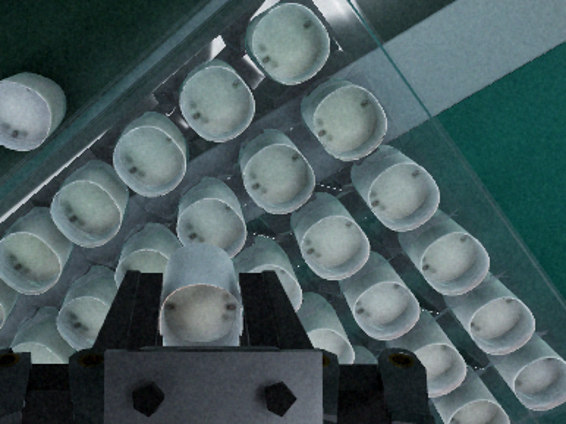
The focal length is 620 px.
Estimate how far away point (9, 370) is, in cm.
14.2
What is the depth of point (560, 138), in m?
0.291
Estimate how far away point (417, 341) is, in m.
0.288
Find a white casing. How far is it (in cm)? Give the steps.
Pixel: (289, 25)
Edges: (263, 68), (315, 16)
Size in pixels = √((315 − 263)² + (68 − 16)²) = 74 px
Physical size ≈ 2.9 cm
Distance = focal length × physical size ÷ size in pixels = 620 × 2.9 ÷ 74 = 24.3 cm
